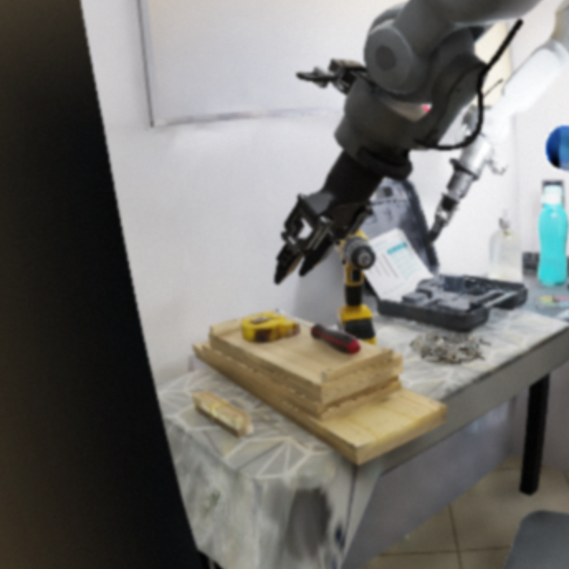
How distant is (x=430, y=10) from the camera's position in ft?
1.39

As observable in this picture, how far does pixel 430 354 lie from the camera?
961mm

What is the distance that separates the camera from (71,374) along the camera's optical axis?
517 millimetres

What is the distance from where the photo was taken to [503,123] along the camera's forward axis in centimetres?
124.2

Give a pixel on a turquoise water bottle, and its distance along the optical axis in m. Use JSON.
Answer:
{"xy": [549, 245], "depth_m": 1.271}

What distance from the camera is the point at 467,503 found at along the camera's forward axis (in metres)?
1.73

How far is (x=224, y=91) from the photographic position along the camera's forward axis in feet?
3.41

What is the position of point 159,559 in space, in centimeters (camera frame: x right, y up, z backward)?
(-12.9, -29.2, -58.6)

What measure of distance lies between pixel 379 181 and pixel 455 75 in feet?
0.47

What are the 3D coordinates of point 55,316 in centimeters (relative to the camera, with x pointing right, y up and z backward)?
(-19.9, -2.8, -50.1)

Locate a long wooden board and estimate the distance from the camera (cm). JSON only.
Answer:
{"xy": [381, 417], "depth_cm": 71.5}

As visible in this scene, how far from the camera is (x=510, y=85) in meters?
1.21

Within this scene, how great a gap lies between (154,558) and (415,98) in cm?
51.9

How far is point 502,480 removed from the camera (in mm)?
1822
